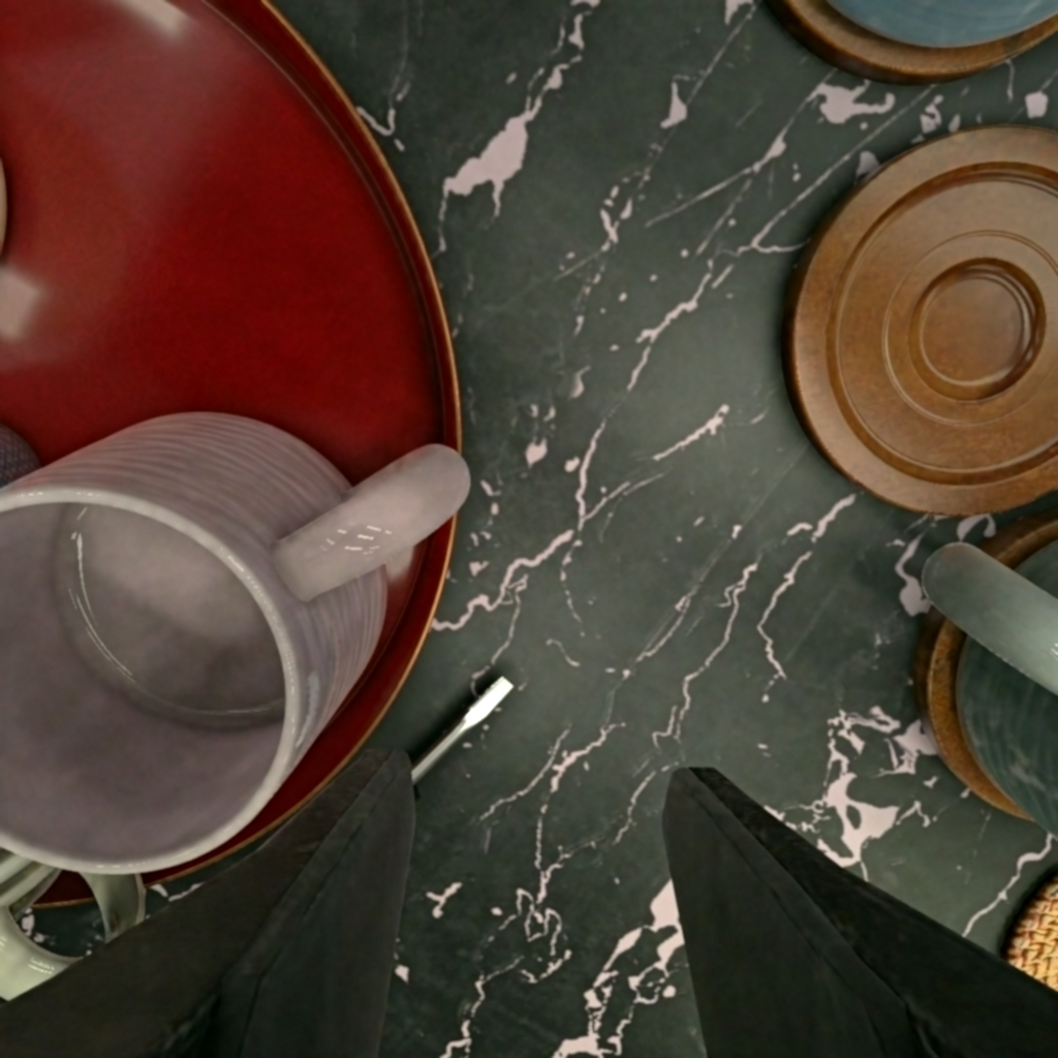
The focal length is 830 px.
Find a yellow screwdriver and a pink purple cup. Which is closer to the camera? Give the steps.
Yellow screwdriver: pixel (492, 696), depth ≈ 26.9 cm
Pink purple cup: pixel (215, 551), depth ≈ 17.4 cm
Comparison: 17.4 < 26.9
Closer: pink purple cup
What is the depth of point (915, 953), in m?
0.064
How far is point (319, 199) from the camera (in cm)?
23.9
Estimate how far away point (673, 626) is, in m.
0.275
